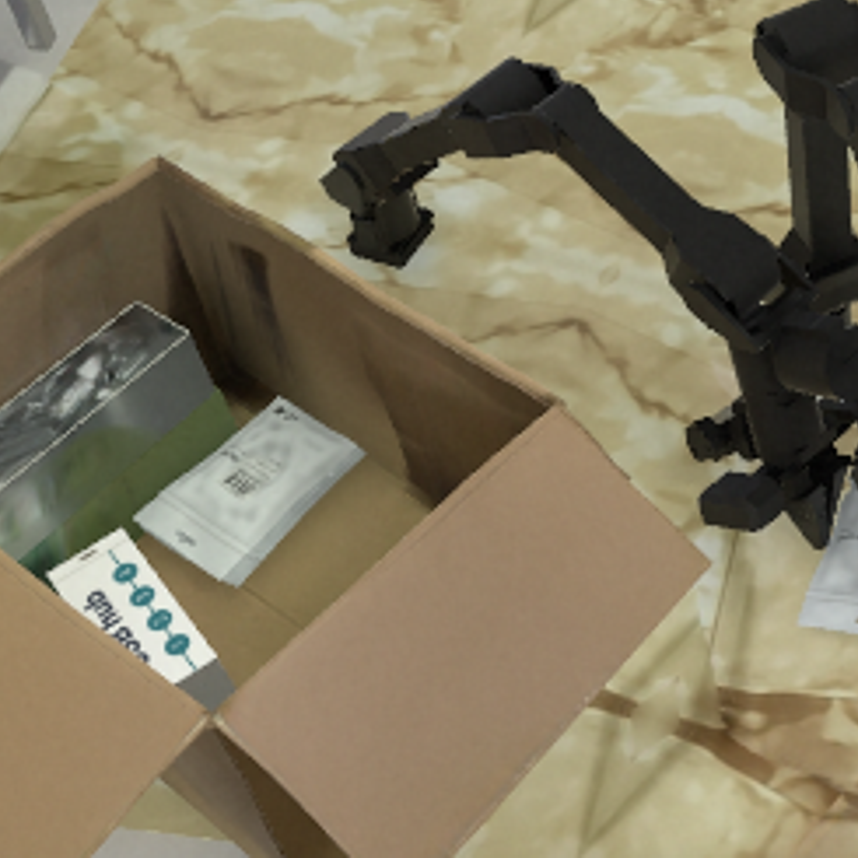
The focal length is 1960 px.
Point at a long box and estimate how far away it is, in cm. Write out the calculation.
Position in the image: (43, 432)
Edge pixels: (33, 381), (115, 477)
Span in the image = √((115 - 33)² + (477 - 381)²) = 126 px
Real span ≈ 10.2 cm
Depth = focal length × real span / span in the image = 1960 × 10.2 / 126 = 158.7 cm
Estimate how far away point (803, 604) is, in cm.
157.2
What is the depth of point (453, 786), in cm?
127.4
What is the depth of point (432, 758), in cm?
127.6
